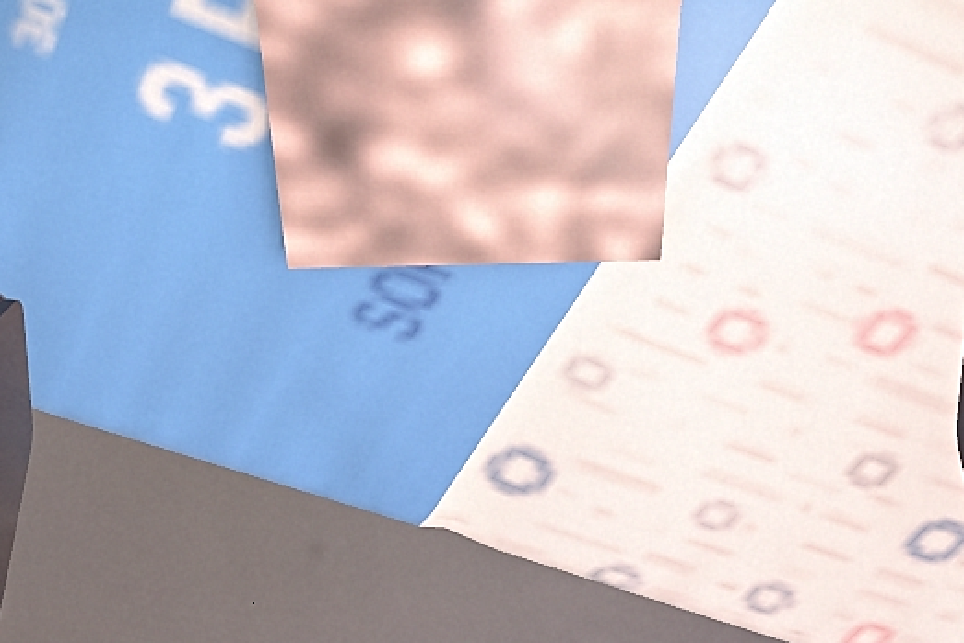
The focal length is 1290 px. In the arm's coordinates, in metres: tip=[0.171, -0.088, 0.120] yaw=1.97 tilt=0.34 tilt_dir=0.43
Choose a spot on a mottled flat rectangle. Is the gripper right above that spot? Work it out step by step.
Mottled flat rectangle: at (423, 43)
Spot straight below the gripper: (478, 48)
Offset right in the picture ~ -0.006 m
Offset up in the picture ~ 0.000 m
Picture right, in the arm's axes = (cos(yaw), sin(yaw)) = (cos(1.97), sin(1.97)) = (-0.389, 0.921)
Picture up, in the arm's axes = (-sin(yaw), cos(yaw)) = (-0.921, -0.389)
Move = offset right * picture right + offset up * picture up = -0.006 * (-0.389, 0.921) + 0.000 * (-0.921, -0.389) = (0.002, -0.006) m
Target = tip + move = (0.171, -0.088) + (0.002, -0.006) = (0.173, -0.094) m
Length of the move = sqrt(0.002**2 + (-0.006)**2) = 0.006 m
Lined up (within 0.02 m)? 0.006 < 0.02, so yes
